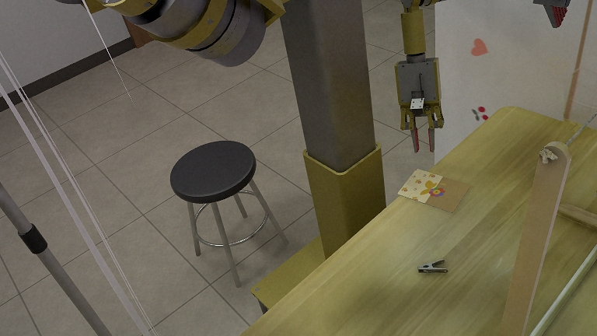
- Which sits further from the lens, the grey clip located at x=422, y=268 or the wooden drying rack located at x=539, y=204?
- The grey clip, by depth.
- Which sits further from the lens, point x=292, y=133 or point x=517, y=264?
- Point x=292, y=133, by depth.
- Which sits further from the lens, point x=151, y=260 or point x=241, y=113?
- Point x=241, y=113, by depth.
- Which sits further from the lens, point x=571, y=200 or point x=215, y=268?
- Point x=215, y=268, by depth.
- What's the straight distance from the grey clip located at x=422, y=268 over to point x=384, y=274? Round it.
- Around 3 inches, point to point.
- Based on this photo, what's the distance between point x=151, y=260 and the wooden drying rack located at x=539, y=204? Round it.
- Just about 74 inches.
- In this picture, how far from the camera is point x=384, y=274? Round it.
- 40 inches from the camera.
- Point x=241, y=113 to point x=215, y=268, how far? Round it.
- 44 inches
